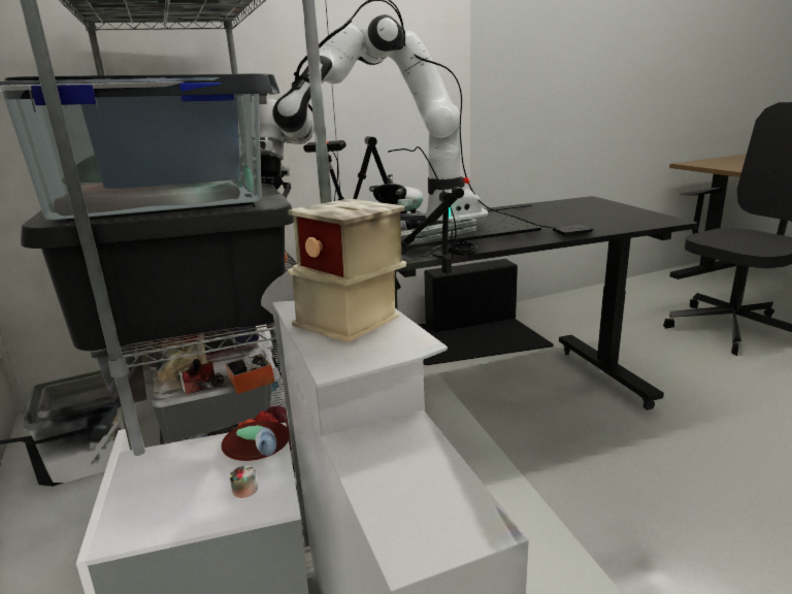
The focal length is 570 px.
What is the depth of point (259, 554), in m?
1.127
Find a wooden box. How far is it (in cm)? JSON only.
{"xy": [333, 242], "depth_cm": 103.0}
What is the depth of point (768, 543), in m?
1.625
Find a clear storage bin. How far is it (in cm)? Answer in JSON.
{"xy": [123, 138], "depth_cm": 116.8}
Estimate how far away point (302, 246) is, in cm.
109.9
